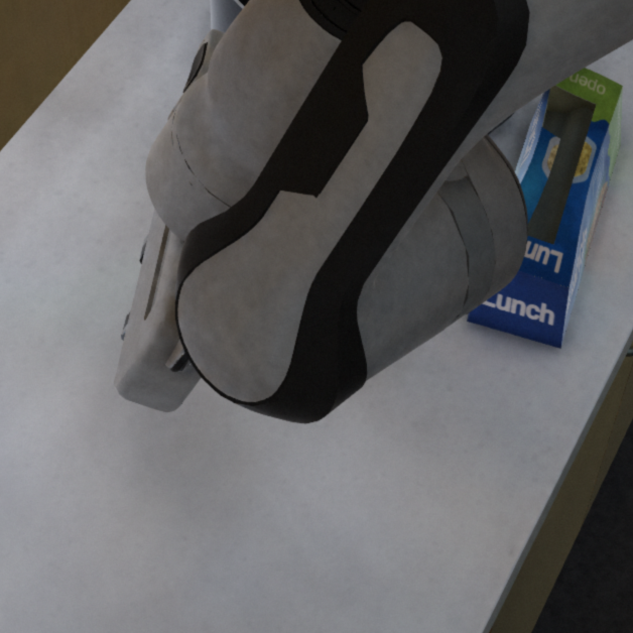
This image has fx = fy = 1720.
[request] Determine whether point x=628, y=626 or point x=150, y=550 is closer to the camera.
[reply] Point x=150, y=550, I think.
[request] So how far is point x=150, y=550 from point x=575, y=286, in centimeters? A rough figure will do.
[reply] approx 32 centimetres
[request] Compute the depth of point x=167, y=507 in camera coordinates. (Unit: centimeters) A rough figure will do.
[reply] Around 103 centimetres.
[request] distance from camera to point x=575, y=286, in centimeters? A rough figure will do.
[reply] I'd estimate 111 centimetres.
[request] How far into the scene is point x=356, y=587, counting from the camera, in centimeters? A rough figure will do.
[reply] Point x=356, y=587 sits about 100 centimetres away.
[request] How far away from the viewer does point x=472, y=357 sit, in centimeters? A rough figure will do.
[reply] That's 111 centimetres.
